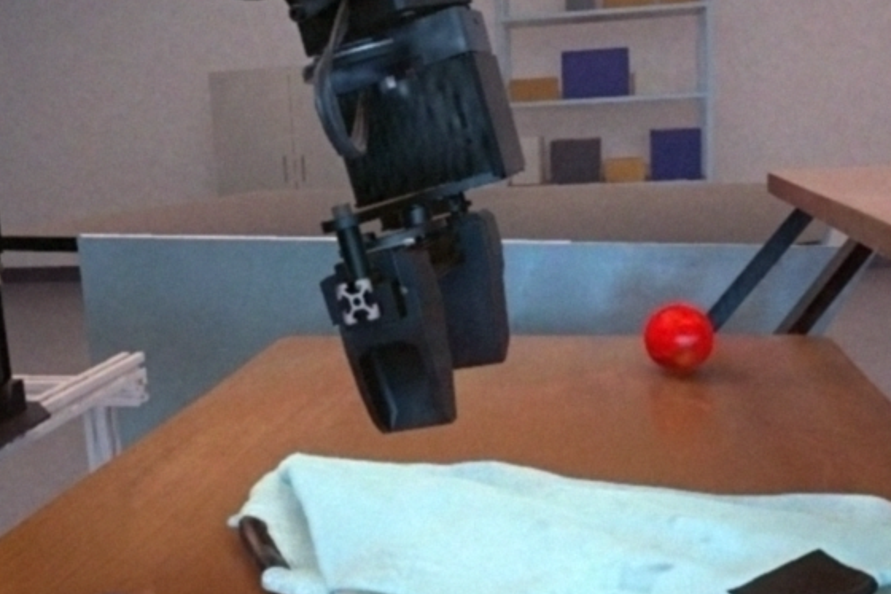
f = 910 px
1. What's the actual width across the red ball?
4.5 cm
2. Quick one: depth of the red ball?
59.4 cm
